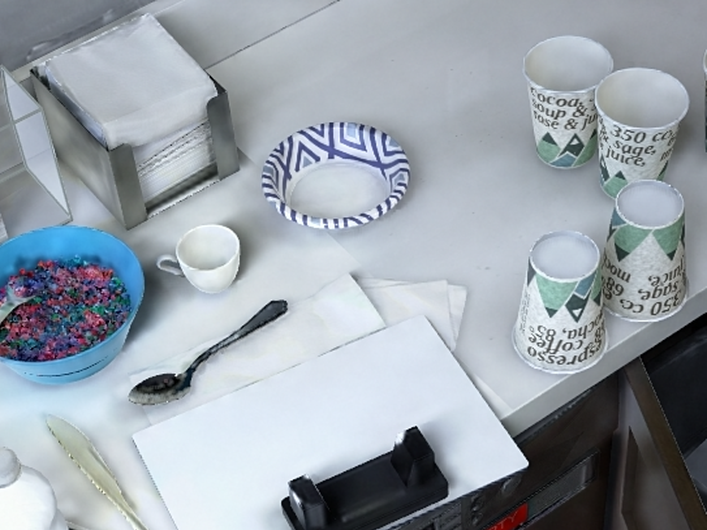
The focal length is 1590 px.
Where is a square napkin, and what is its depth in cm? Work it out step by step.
Location: (149, 83)
Edge pixels: (80, 110), (192, 57)
Size in the image = √((192 - 80)² + (110 - 57)²) = 124 px
Real size ≈ 12.8 cm
Distance from the camera = focal length · real size / size in the image = 1590 · 12.8 / 124 = 164.1 cm
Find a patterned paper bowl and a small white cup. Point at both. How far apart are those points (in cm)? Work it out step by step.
Patterned paper bowl: pixel (323, 186), depth ≈ 164.4 cm
Small white cup: pixel (212, 258), depth ≈ 157.6 cm
Offset in the image plane ≈ 13.5 cm
Depth offset = 164.4 - 157.6 = 6.8 cm
Distance = √(offset in the image plane² + depth offset²) = √(13.5² + 6.8²) = 15.1 cm
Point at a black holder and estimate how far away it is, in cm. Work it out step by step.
Location: (324, 528)
Edge pixels: (289, 524), (434, 460)
Size in the image = √((434 - 289)² + (524 - 460)²) = 158 px
Real size ≈ 13.5 cm
Distance from the camera = focal length · real size / size in the image = 1590 · 13.5 / 158 = 135.9 cm
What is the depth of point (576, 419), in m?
1.505
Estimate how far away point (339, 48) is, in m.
1.790
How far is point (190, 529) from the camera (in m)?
1.374
